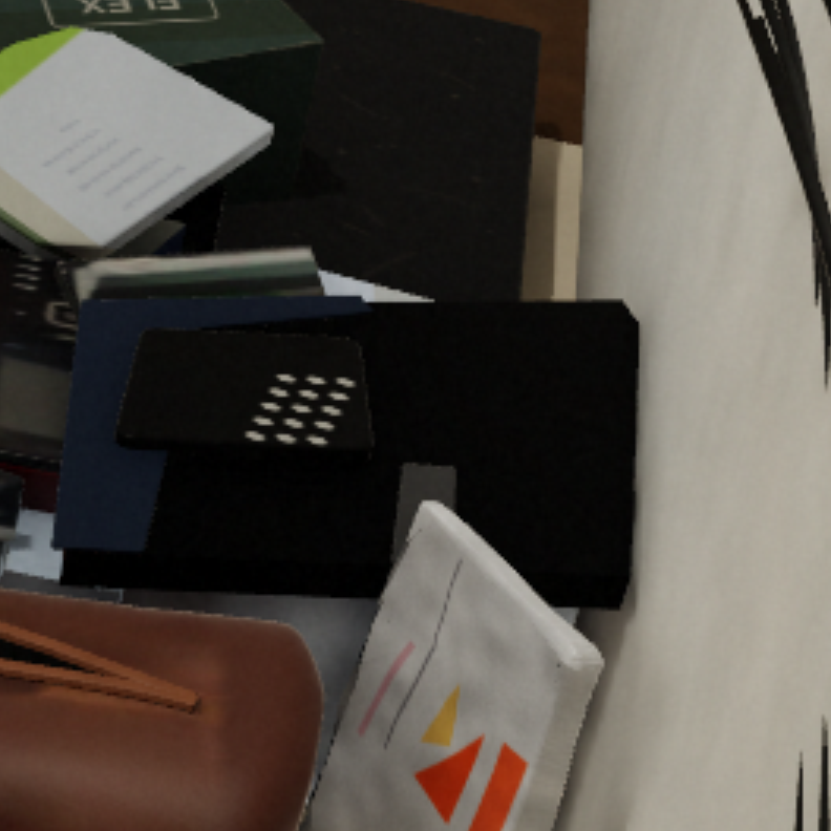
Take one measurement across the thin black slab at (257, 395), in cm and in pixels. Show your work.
True size ≈ 7.8 cm
Edge pixels: (126, 389), (367, 401)
Size in the image = √((367 − 126)² + (401 − 389)²) = 241 px
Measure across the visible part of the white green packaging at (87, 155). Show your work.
True size ≈ 8.2 cm
Edge pixels: (12, 45), (140, 232)
Size in the image = √((140 − 12)² + (232 − 45)²) = 227 px
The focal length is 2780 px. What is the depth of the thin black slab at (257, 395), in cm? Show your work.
Distance = focal length × true size / size in the image = 2780 × 7.8 / 241 = 90.0 cm
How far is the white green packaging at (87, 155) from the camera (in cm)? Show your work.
Distance = focal length × true size / size in the image = 2780 × 8.2 / 227 = 100.4 cm
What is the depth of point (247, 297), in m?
0.934
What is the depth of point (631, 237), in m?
1.064
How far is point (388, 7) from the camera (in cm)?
124.9
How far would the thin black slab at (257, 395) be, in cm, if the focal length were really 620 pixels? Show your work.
Distance = focal length × true size / size in the image = 620 × 7.8 / 241 = 20.1 cm
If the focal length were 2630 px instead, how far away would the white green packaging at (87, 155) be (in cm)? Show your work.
Distance = focal length × true size / size in the image = 2630 × 8.2 / 227 = 95.0 cm
